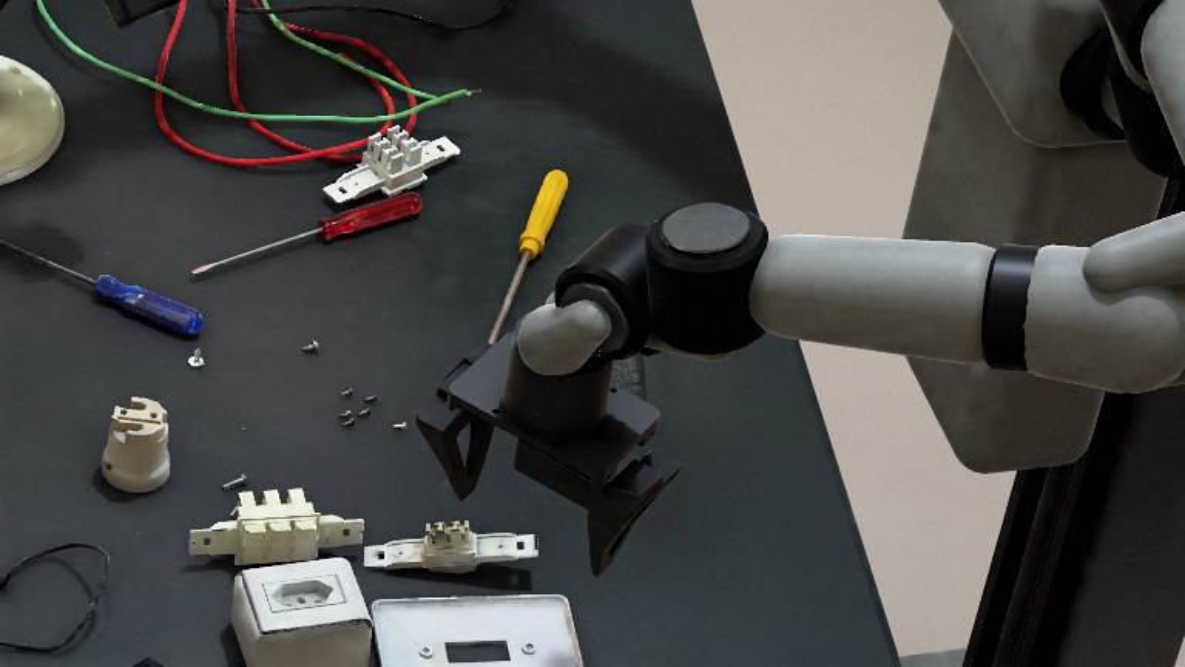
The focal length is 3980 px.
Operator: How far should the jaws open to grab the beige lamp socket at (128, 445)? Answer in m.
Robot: 0.04m.
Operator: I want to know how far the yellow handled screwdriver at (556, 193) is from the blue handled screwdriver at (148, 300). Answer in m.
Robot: 0.30m.
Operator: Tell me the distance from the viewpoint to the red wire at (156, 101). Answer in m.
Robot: 2.68m.
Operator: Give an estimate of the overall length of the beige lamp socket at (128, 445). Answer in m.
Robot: 0.06m.
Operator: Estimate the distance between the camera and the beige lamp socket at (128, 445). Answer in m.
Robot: 2.38m.
